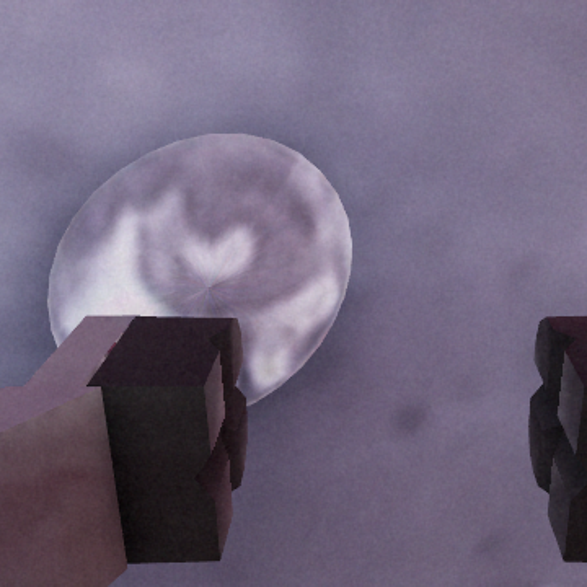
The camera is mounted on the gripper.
Point (274, 173): lateral and vertical shift needed to align the TCP? (Unit: cm)

Left 1.3 cm and up 1.9 cm

Side of point (175, 308) with respect to the end effector: left or right?

Left

Could you tell me how far to the left or right point (129, 230) is from the fingers? (Unit: cm)

Left 2.8 cm

Please tell me how far I should go up or down in the gripper's own frame to center on point (175, 308). (Unit: cm)

Up 0.5 cm

Along the approach axis only, how far from the fingertips to point (274, 173)? (Unit: cm)

1.1 cm

